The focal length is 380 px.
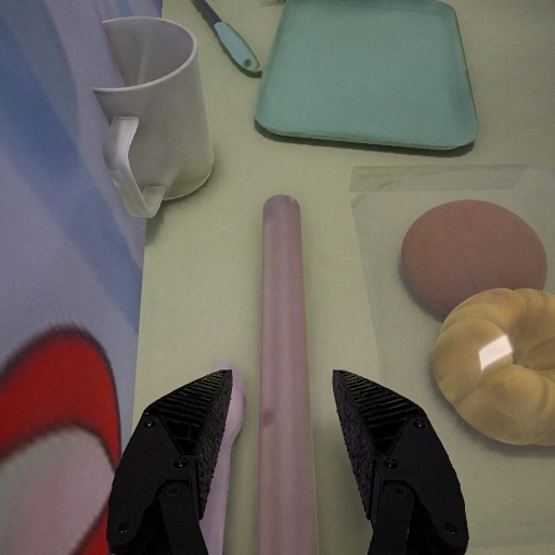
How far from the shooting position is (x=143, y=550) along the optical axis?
0.10 m

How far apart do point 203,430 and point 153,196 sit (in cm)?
21.8

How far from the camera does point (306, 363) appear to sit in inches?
8.80

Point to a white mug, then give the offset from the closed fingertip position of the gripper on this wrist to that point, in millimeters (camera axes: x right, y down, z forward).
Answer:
(154, 51), offset (-102, -233, 110)

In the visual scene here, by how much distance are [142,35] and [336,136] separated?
0.595 ft

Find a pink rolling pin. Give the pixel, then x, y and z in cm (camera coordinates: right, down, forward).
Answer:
(287, 455), at (0.5, 9.0, 19.0)

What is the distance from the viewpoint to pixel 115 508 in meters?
0.10

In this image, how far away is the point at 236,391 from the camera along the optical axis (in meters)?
0.23

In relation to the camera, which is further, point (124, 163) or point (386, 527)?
point (124, 163)

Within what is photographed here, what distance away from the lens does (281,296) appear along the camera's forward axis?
0.24 meters

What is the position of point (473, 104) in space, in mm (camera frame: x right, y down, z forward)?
(197, -174, 379)

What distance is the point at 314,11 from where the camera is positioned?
511 mm

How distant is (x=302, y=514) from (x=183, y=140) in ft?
0.84

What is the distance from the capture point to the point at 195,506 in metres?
0.12

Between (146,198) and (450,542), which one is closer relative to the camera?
(450,542)

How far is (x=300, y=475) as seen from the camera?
7.36 inches

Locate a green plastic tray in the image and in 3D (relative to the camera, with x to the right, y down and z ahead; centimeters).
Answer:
(325, 55), at (5.8, -26.5, 45.0)

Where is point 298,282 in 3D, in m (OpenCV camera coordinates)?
(0.014, 0.003, 0.250)

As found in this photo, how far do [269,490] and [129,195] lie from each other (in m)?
0.20

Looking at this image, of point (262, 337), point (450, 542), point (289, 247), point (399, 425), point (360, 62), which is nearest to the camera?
point (450, 542)
